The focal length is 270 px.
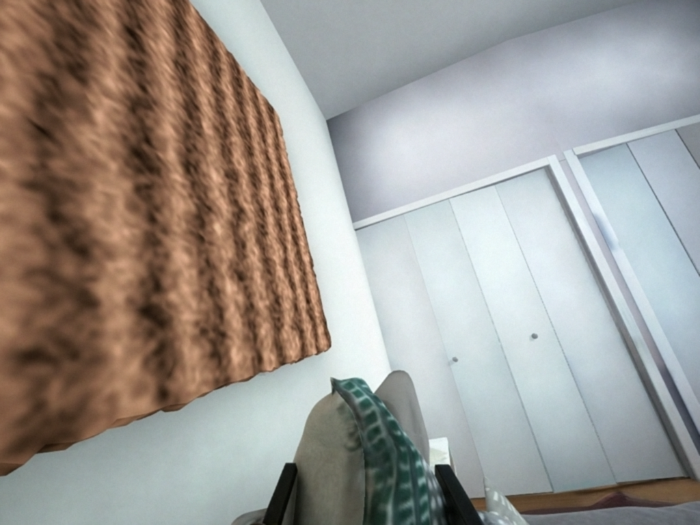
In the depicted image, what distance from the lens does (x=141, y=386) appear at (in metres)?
0.383

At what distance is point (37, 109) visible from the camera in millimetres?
361

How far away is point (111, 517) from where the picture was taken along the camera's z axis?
0.330m

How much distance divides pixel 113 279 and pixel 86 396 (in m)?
0.151

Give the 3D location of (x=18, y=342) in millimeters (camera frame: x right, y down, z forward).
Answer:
(-342, 83, 283)

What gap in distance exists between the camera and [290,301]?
34.33 inches

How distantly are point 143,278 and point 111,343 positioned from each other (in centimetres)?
10.7

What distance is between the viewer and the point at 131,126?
49.5 cm

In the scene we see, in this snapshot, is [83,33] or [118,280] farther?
[83,33]

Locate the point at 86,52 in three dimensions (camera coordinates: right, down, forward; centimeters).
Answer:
(-43.2, -34.3, 45.0)

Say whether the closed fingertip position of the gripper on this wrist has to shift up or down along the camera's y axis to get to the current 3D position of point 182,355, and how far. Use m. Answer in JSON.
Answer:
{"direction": "down", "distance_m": 0.051}

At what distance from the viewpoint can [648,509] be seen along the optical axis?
919 millimetres

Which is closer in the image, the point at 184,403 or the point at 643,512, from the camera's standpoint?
the point at 184,403

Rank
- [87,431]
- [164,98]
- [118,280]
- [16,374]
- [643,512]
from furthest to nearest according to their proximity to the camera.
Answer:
[643,512]
[164,98]
[118,280]
[87,431]
[16,374]

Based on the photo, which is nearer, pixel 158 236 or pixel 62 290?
pixel 62 290

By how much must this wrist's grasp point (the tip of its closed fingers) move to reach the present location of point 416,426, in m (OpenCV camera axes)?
(0.225, 0.471, 0.827)

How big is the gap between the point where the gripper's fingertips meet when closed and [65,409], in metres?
0.370

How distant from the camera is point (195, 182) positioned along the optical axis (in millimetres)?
611

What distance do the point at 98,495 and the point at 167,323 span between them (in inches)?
8.43

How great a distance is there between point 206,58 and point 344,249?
125.0 cm

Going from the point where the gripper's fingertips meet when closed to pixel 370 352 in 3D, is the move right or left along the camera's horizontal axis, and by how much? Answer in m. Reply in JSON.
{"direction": "right", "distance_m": 0.124}

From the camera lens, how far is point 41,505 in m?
0.281

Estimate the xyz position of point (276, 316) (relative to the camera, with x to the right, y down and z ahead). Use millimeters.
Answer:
(-206, 150, 769)

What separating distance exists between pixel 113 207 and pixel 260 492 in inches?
23.44

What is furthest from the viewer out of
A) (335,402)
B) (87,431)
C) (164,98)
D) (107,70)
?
(164,98)

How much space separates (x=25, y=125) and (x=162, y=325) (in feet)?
1.004

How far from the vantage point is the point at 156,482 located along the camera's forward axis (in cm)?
38.7
